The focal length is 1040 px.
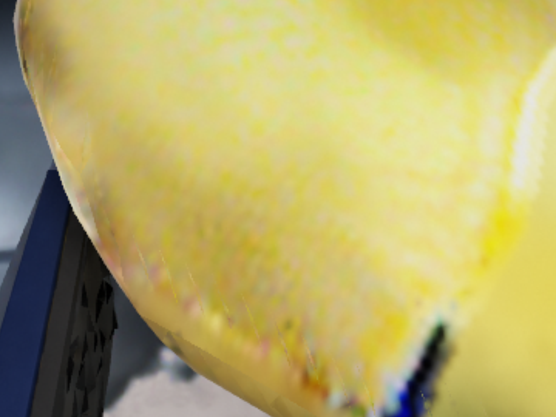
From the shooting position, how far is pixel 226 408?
0.248 metres

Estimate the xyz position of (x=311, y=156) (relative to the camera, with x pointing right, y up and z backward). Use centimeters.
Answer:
(0.3, 0.5, -10.2)

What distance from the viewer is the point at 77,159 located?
10.7 centimetres

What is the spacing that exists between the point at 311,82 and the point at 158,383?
0.160 metres

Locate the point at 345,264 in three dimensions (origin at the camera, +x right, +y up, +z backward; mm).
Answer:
(6, -5, -100)

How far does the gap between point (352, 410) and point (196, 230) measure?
23 mm

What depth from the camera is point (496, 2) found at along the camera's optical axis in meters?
0.115

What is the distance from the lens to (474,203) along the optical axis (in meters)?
0.102

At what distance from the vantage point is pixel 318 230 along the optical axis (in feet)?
0.330

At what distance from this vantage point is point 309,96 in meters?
0.104

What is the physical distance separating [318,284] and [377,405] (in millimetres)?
13

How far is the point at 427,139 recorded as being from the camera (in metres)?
0.104

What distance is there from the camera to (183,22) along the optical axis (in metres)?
0.107
